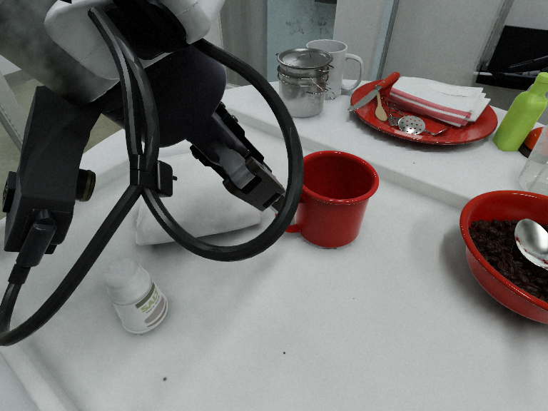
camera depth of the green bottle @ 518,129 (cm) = 49.5
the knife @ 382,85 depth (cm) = 64.4
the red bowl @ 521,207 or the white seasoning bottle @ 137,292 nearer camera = white seasoning bottle
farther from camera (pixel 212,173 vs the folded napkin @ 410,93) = folded napkin @ 410,93
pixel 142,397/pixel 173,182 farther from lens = pixel 173,182
